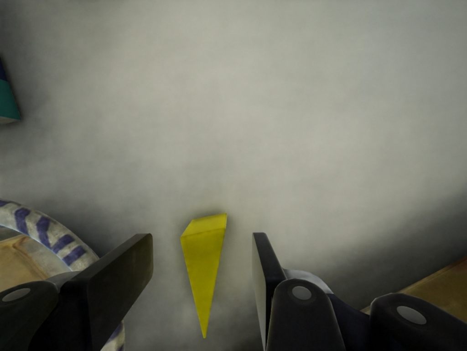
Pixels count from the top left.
Determine if the end effector, advanced 8 centimetres along its pointing direction, would still be short of the point at (26, 74). True or false?

False

Are the gripper fingertips closer than 30 centimetres to the point at (347, 57)? True or false?

True

tool tip to the yellow block near (200, 256), distance please
[cm]

1.1 centimetres

